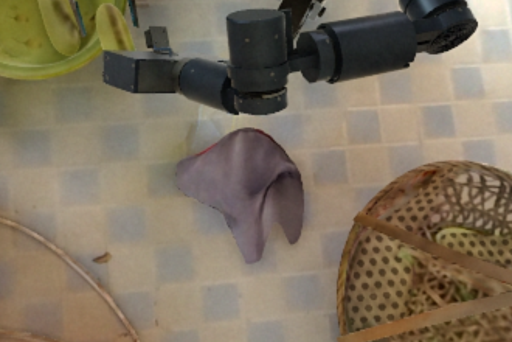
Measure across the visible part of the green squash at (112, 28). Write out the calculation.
True size ≈ 4.4 cm
Endpoints: (97, 34), (126, 24)
Size in pixels = √((126 - 97)² + (34 - 24)²) = 31 px
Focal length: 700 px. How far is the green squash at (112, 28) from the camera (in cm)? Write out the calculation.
Depth = focal length × true size / size in pixels = 700 × 4.4 / 31 = 99.4 cm
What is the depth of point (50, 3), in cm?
120.3
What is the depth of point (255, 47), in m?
0.761
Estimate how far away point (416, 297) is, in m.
1.252
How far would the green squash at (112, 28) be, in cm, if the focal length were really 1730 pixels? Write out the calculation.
Depth = focal length × true size / size in pixels = 1730 × 4.4 / 31 = 245.5 cm
